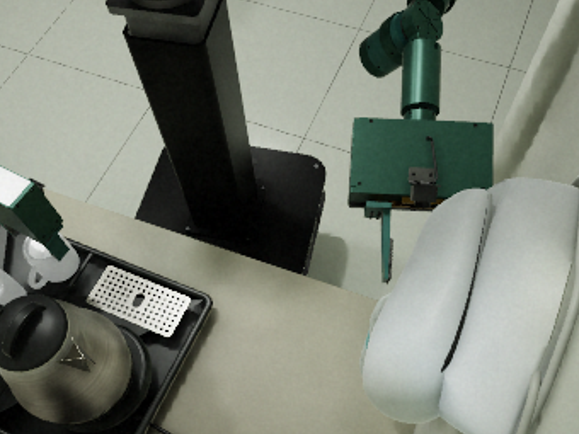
A grasp on the steel drip grate @ [137, 286] requires a jaw opening of about 7.0 cm.
